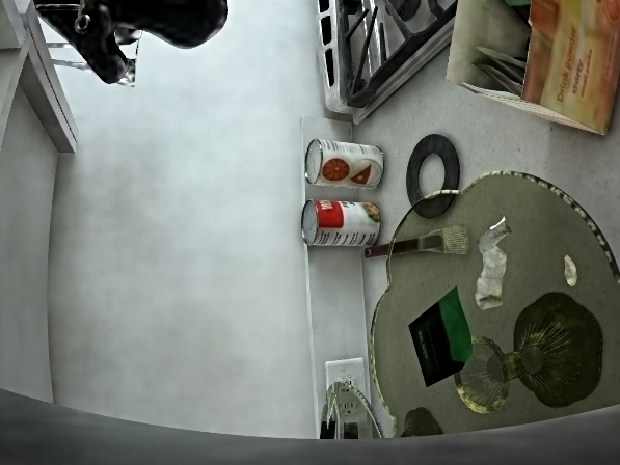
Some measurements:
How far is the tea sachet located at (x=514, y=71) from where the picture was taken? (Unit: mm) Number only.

261

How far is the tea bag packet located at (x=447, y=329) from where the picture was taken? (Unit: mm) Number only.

301

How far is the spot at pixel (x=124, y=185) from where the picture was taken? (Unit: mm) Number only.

591

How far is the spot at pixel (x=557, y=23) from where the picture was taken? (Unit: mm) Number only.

201

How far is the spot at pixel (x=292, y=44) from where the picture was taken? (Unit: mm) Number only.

749

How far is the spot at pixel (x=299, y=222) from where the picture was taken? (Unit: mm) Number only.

683

